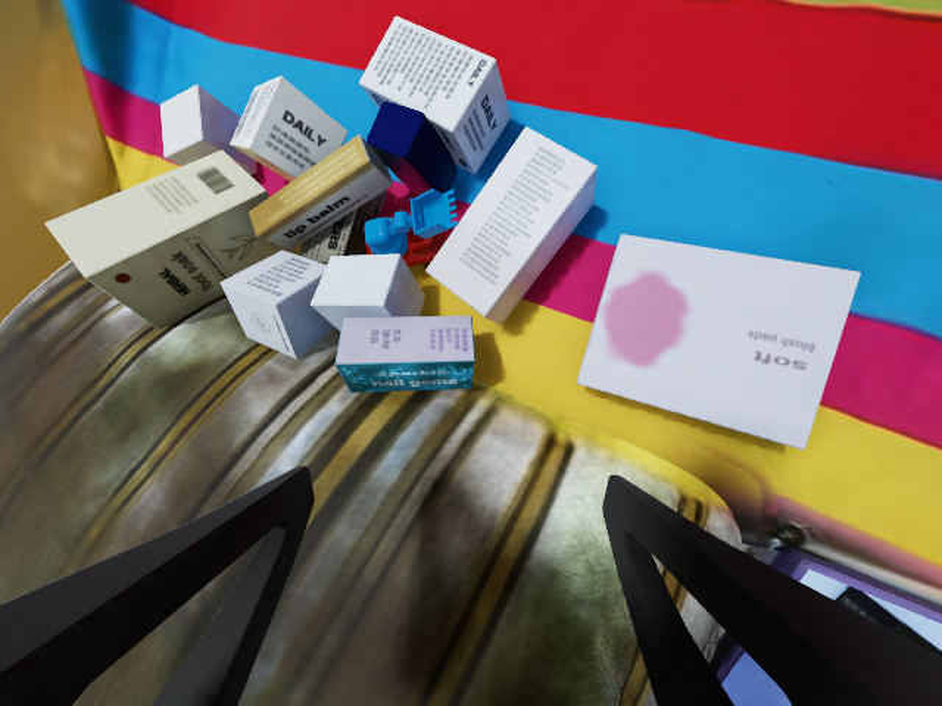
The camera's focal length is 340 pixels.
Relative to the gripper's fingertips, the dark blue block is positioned 2 centimeters left, 11 centimeters up and 12 centimeters forward.
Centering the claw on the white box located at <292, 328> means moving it 9 centimeters left and 2 centimeters up.
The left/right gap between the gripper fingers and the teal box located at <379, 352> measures 4 centimeters left.
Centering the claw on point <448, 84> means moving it 1 centimeter left and 14 centimeters up.
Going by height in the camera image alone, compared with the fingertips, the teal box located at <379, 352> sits higher.
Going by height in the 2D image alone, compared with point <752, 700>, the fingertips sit higher.
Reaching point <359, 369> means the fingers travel 5 centimeters left, 1 centimeter up and 7 centimeters forward.
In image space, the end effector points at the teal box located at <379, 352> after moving up.
